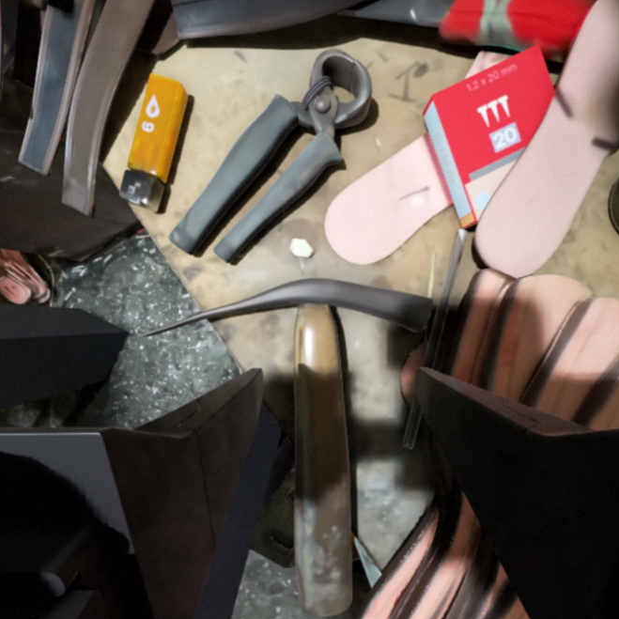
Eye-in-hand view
- distance from fingertips to the pink insoles at pixel (531, 206): 14.8 centimeters
- the red box at pixel (511, 103) horizontal side vs hand: right
- fingertips to the brown wooden handled hammer at pixel (322, 416): 4.5 centimeters
